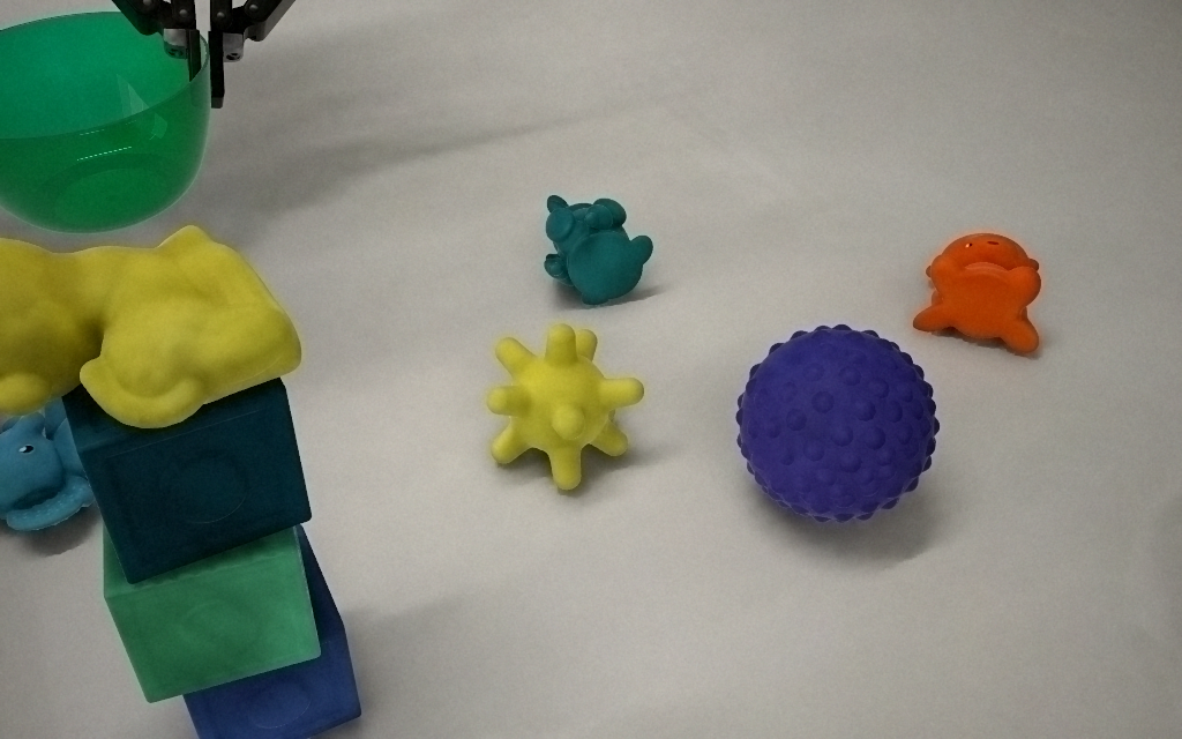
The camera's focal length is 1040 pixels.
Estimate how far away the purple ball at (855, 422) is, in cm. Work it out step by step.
Actual span: about 8.0 cm
Endpoints: (740, 428), (936, 419)
Span in pixels = sqrt((936 - 740)^2 + (428 - 419)^2) = 196 px
Depth = focal length * actual span / span in pixels = 1040 * 8.0 / 196 = 42.4 cm
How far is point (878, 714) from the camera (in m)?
0.389
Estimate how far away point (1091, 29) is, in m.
0.968
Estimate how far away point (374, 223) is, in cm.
66.3
